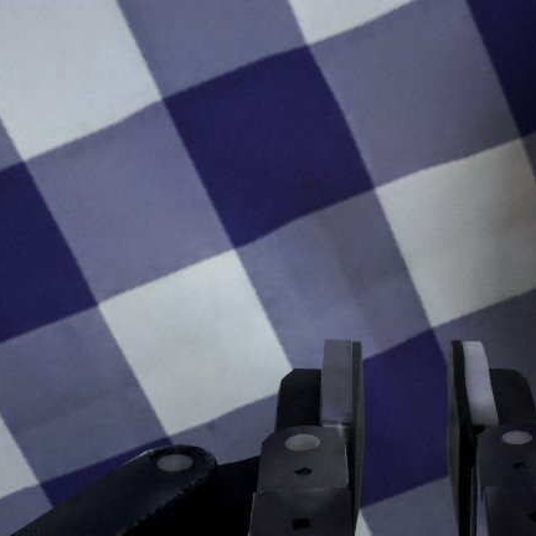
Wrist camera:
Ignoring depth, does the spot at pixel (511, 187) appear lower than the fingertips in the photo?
No

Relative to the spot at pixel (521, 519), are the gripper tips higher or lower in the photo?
Higher

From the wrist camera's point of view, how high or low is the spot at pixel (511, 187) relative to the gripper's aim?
Up: 1.1 centimetres

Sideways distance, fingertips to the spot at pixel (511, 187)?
Right: 3.2 centimetres

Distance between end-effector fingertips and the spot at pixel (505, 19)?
12.0 centimetres

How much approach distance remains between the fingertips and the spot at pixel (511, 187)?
10.2 centimetres

